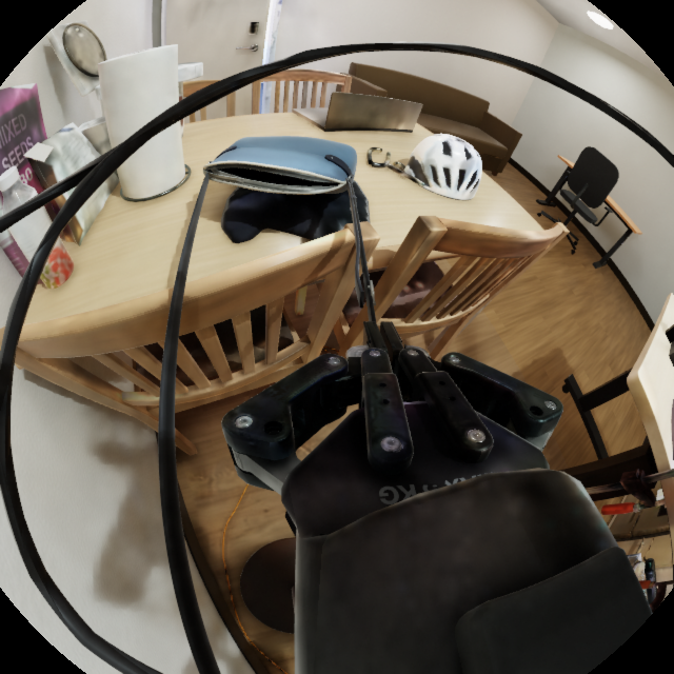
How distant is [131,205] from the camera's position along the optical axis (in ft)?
1.393

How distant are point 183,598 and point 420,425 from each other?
0.351 feet

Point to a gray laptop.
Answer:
(362, 116)

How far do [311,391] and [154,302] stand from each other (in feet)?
0.618

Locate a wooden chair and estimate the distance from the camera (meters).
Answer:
[412,306], 0.824 meters

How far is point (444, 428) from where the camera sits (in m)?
0.080

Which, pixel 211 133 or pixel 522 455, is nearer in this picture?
pixel 522 455

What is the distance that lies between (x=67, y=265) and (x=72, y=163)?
0.666 ft

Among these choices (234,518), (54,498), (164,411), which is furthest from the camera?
(234,518)

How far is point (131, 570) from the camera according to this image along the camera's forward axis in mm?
329

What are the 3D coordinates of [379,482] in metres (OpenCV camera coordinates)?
(0.011, 0.037, 0.067)

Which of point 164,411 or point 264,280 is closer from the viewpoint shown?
point 164,411

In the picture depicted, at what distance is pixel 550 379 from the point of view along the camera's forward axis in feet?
4.525

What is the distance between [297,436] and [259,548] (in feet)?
3.268

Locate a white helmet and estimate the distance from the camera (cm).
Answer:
(433, 156), 54.9 cm

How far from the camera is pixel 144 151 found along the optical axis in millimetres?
351

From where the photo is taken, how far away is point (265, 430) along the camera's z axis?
0.275ft

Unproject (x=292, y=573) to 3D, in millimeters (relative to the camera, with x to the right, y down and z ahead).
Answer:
(-151, 796, 738)

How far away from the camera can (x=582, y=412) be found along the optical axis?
1.066 meters

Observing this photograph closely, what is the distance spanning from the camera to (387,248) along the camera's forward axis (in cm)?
46.1
